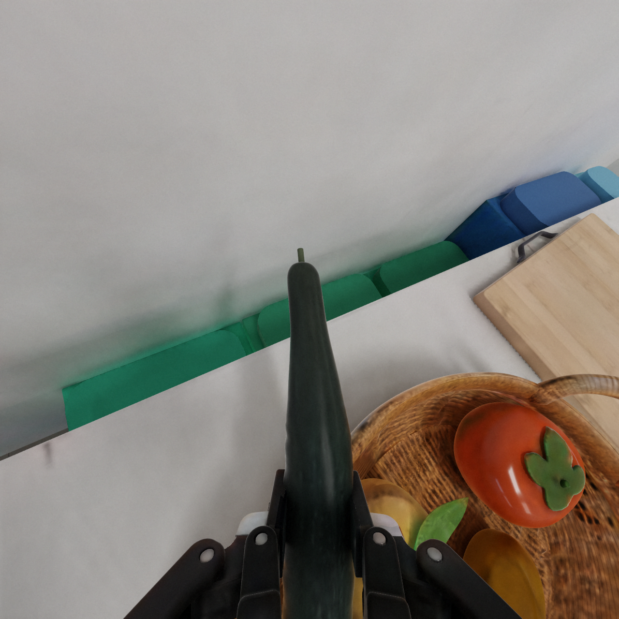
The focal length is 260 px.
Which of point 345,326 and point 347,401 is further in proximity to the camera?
point 345,326

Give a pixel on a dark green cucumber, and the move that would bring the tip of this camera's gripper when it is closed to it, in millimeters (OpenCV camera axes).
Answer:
(323, 469), offset (2, -25, -25)

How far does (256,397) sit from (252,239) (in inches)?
7.43

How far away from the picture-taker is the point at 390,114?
9.85 inches

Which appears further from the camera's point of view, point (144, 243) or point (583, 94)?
point (583, 94)

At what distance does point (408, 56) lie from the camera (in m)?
0.208

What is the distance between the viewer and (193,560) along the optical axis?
0.088m

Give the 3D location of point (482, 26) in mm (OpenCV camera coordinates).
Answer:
(145, -238, 215)

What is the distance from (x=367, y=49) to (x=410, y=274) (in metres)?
0.480

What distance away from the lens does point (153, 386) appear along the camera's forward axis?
421 mm

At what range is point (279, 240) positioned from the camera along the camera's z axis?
348 mm

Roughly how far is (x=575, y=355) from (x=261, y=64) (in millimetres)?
445

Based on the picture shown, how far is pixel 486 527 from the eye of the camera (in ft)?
0.740

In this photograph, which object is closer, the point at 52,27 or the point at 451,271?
the point at 52,27

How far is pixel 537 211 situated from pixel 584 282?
0.260 metres

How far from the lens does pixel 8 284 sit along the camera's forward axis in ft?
0.717

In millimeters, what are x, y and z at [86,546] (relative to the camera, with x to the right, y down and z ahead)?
(-156, 166, 179)

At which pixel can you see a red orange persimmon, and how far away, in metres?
[532,493], 0.182 metres

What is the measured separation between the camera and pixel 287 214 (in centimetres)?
31.0
